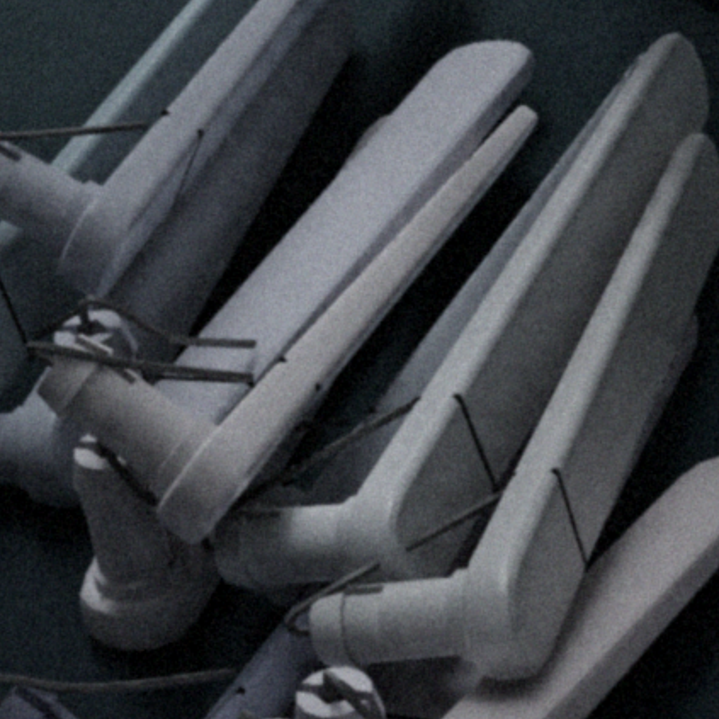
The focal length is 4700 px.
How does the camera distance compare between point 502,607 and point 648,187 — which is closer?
point 502,607

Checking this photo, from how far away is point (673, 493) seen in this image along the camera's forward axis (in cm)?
53.1

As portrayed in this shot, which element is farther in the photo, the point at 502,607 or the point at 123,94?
the point at 123,94

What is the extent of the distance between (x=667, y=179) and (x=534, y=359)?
3.8cm

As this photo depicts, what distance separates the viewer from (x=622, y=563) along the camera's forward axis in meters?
0.52

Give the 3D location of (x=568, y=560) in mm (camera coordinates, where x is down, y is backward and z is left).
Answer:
(22, -506, -23)

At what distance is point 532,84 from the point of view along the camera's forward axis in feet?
2.01

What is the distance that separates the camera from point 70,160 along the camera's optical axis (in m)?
0.58

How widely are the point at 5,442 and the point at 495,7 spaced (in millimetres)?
114

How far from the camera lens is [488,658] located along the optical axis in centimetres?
49.1

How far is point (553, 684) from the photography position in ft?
1.61

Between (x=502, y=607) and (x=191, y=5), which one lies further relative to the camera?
(x=191, y=5)

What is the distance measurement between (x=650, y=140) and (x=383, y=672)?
0.09 m

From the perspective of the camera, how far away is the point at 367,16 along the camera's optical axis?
0.63m

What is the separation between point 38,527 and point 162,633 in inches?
1.21

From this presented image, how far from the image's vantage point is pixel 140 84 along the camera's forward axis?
59.4 cm

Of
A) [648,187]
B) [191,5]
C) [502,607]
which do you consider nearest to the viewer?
[502,607]

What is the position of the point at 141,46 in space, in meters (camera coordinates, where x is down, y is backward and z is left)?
(-0.042, -0.634, 0.029)

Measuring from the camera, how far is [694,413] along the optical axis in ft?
1.80

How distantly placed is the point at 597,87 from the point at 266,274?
63 millimetres

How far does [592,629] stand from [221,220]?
0.340 feet

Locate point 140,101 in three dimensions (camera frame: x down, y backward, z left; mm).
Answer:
(-33, -593, 28)

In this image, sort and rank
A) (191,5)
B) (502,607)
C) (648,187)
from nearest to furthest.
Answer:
(502,607)
(648,187)
(191,5)
